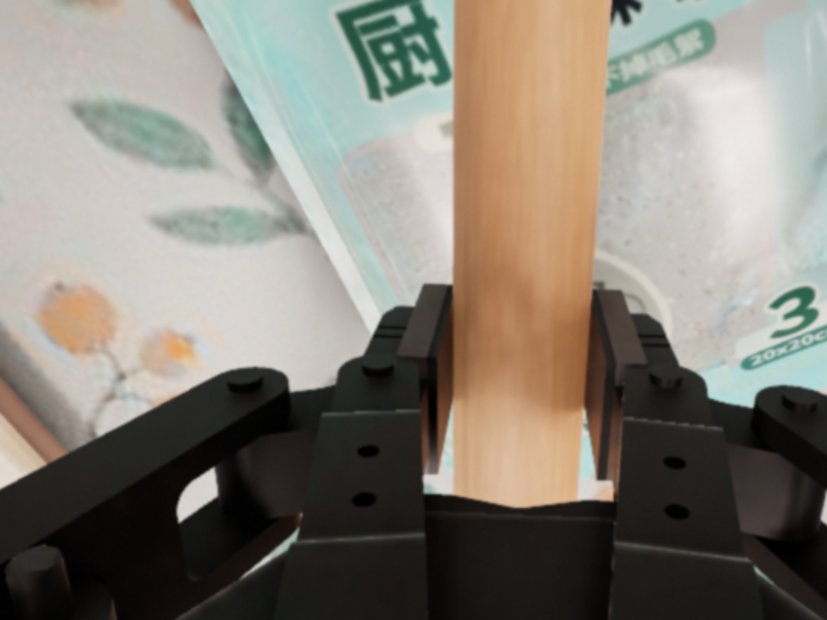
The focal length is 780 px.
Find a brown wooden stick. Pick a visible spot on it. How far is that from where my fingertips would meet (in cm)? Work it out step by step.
Where the fingertips would meet: at (520, 343), depth: about 15.6 cm
Brown wooden stick: at (545, 244), depth: about 13.4 cm
Ahead = object depth - fingertip depth = 13.4 - 15.6 = -2.2 cm
Right of the fingertips: about 0.4 cm
Down from the fingertips: about -1.8 cm
Distance = sqrt(ahead^2 + right^2 + down^2) = sqrt((-2.2)^2 + 0.4^2 + (-1.8)^2) = 2.9 cm
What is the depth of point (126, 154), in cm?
24.1
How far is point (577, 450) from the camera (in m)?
0.158
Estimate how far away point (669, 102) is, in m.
0.206
